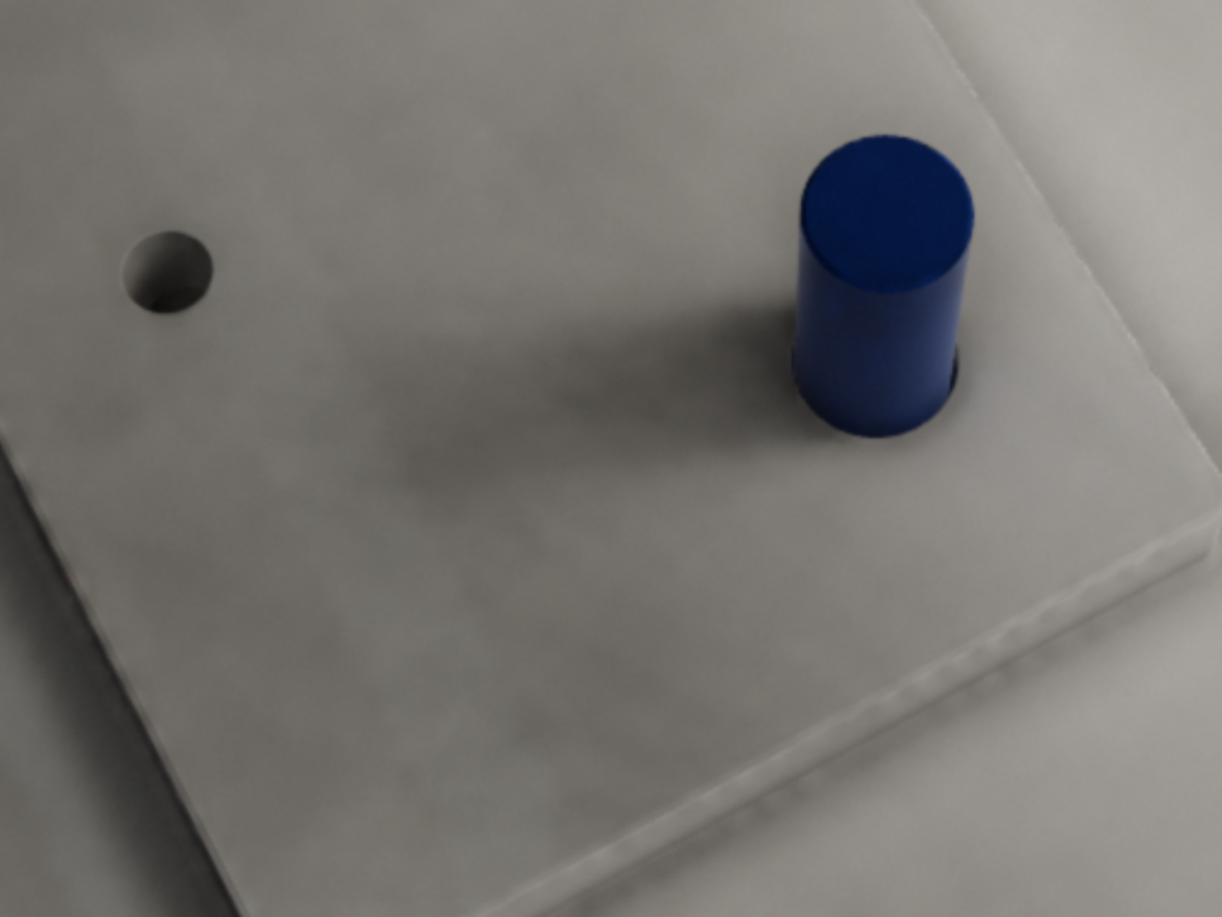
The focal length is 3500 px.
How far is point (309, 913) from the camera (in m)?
0.332
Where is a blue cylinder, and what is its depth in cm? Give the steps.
Position in the image: (876, 290)
Opposite edges: (796, 283), (964, 289)
Apparent size = √((964 − 796)² + (289 − 283)²) = 168 px
Real size ≈ 1.6 cm
Depth = focal length × real size ÷ apparent size = 3500 × 1.6 ÷ 168 = 33.3 cm
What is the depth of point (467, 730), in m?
0.340
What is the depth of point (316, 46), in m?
0.369
